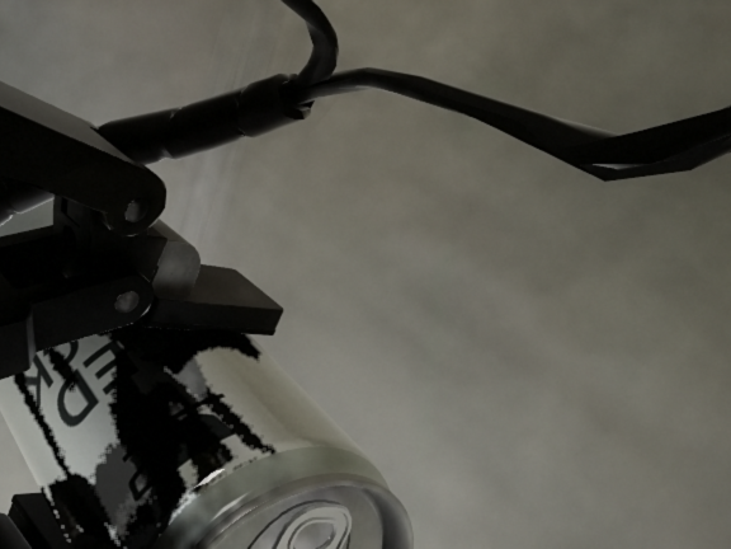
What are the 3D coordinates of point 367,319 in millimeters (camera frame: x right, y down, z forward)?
(1, 13, 288)

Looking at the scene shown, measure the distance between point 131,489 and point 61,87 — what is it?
0.17 metres

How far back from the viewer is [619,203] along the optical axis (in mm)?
229

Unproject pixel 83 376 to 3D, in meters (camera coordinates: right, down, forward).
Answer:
(-0.057, 0.021, 0.197)

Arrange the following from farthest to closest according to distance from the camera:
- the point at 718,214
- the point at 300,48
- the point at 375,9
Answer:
1. the point at 300,48
2. the point at 375,9
3. the point at 718,214

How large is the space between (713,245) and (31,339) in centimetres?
14.2

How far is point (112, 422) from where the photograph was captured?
18.4 centimetres

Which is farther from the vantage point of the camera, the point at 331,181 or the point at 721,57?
the point at 331,181

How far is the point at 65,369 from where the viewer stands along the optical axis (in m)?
0.20

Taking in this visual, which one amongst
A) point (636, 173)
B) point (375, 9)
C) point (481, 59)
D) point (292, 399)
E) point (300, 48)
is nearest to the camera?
point (636, 173)

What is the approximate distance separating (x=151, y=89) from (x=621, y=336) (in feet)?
0.60

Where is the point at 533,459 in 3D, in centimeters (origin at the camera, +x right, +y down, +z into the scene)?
(4.2, 4.6, 24.1)

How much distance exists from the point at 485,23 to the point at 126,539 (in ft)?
0.54

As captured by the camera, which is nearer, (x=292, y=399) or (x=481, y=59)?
(x=292, y=399)

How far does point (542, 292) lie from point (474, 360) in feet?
0.09

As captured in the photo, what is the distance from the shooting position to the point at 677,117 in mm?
217

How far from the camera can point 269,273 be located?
32.3cm

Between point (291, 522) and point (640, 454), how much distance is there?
0.300 ft

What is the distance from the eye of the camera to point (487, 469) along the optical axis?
0.25 meters

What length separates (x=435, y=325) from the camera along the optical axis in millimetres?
268

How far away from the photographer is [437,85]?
0.15 metres

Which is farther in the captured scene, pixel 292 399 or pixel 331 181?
pixel 331 181

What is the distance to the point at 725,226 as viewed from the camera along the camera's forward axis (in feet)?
0.68
